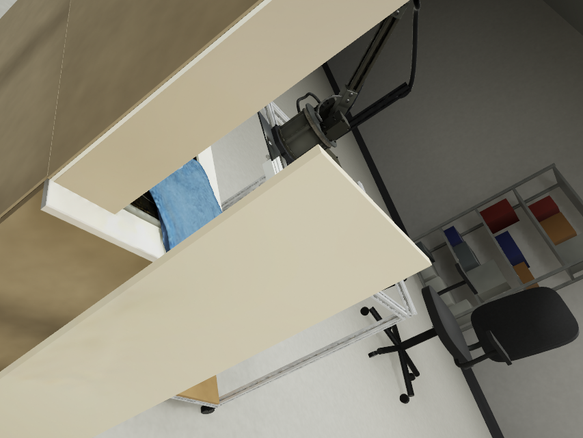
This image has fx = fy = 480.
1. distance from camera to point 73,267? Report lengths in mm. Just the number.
575
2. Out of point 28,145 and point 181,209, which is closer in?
point 28,145
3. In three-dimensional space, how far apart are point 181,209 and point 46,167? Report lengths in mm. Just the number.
178
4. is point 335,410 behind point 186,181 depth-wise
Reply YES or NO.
YES
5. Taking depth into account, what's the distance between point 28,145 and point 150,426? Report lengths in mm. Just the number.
994
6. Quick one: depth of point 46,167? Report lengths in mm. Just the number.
468
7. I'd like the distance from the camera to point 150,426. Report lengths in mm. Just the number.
1280
